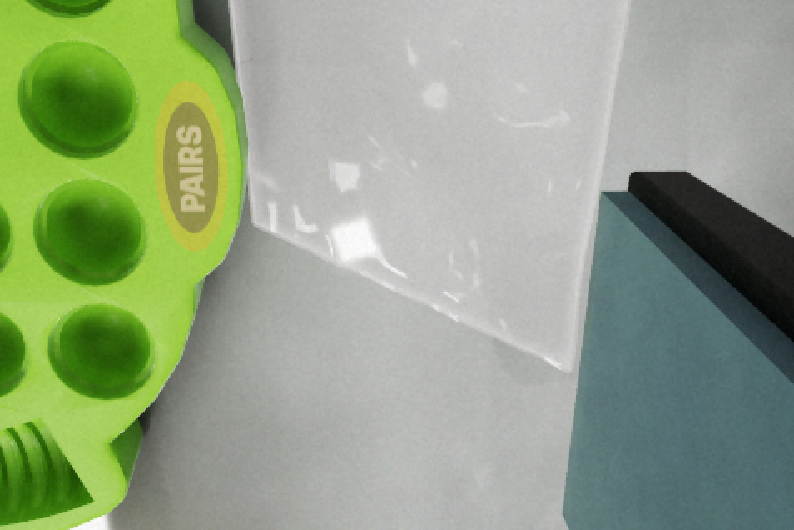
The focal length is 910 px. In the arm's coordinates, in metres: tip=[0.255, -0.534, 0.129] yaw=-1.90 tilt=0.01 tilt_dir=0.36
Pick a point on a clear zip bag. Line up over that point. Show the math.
Clear zip bag: at (420, 24)
Spot straight below the gripper: (289, 111)
Offset right in the image: about 0.021 m
Offset up in the image: about 0.015 m
Image right, in the arm's axes = (cos(yaw), sin(yaw)) = (cos(-1.90), sin(-1.90)) = (-0.323, -0.946)
Image up, in the arm's axes = (-sin(yaw), cos(yaw)) = (0.946, -0.323)
Move = offset right * image right + offset up * image up = 0.021 * (-0.323, -0.946) + 0.015 * (0.946, -0.323) = (0.007, -0.025) m
Target = tip + move = (0.255, -0.534) + (0.007, -0.025) = (0.262, -0.559) m
Length of the move = sqrt(0.007^2 + (-0.025)^2) = 0.026 m
Lined up before the move (within 0.02 m)? 0.026 >= 0.02, so no
